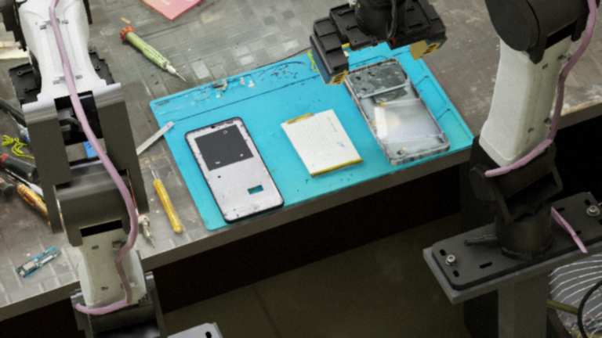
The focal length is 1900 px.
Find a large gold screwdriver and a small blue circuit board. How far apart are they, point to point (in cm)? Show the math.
Large gold screwdriver: pixel (23, 191), depth ≈ 224.2 cm
Small blue circuit board: pixel (23, 270), depth ≈ 216.5 cm
Gap across the image ≈ 9.0 cm
Depth gap = 224.2 - 216.5 = 7.7 cm
Total distance = √(gap across the image² + depth gap²) = √(9.0² + 7.7²) = 11.8 cm
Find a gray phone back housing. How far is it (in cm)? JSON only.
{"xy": [379, 83], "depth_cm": 233.2}
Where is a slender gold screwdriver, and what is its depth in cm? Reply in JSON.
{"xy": [163, 197], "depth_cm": 221.8}
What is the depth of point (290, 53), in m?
2.398
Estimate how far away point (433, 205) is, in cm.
331.2
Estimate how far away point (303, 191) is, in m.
2.218
